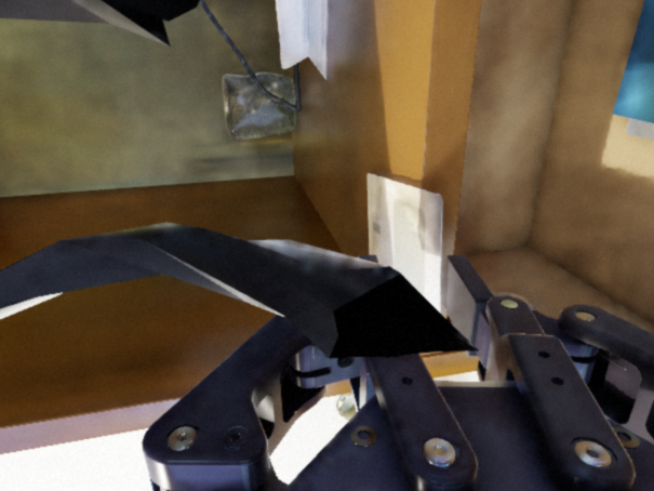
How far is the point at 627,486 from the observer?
6.7cm

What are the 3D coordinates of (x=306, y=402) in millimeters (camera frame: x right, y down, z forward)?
(-6, 44, 120)

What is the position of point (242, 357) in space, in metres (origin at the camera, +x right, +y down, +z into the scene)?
(-0.020, 0.027, 0.103)

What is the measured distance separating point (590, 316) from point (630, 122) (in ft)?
0.467

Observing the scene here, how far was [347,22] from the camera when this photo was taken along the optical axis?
0.836ft

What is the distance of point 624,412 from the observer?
11.5 cm

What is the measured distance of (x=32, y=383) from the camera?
7.96 inches

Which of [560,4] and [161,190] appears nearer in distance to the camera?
[560,4]

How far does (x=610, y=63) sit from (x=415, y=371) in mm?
218

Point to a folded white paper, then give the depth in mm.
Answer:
(304, 37), 355 mm

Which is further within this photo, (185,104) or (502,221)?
(185,104)

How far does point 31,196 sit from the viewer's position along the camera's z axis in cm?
48.7

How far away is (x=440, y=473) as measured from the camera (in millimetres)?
68

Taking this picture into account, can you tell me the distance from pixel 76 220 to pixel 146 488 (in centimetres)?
57.3

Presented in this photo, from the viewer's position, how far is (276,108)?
463mm

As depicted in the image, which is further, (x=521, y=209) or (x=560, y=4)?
(x=521, y=209)

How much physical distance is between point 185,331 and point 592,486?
0.211 m

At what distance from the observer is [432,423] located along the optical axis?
77 mm
